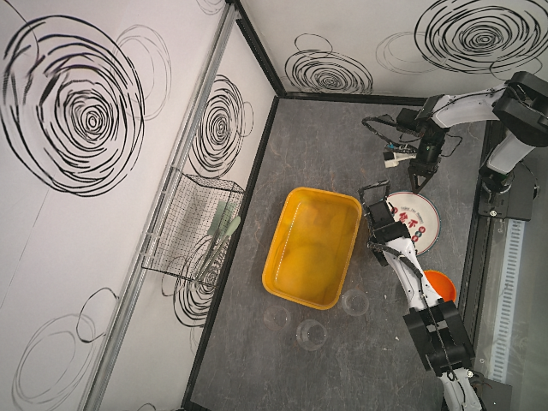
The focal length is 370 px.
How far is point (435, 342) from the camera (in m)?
0.668
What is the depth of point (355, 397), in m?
1.025
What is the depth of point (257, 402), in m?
1.109
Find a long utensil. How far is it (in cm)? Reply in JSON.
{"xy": [235, 223], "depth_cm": 91.8}
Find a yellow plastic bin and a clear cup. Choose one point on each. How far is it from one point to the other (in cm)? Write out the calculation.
Yellow plastic bin: at (321, 218), depth ≈ 121.4 cm
Clear cup: at (277, 317), depth ≈ 116.1 cm
Difference across the image ≈ 34.0 cm
Depth difference = 121.4 - 116.1 = 5.3 cm
Total distance = √(difference across the image² + depth difference²) = √(34.0² + 5.3²) = 34.4 cm
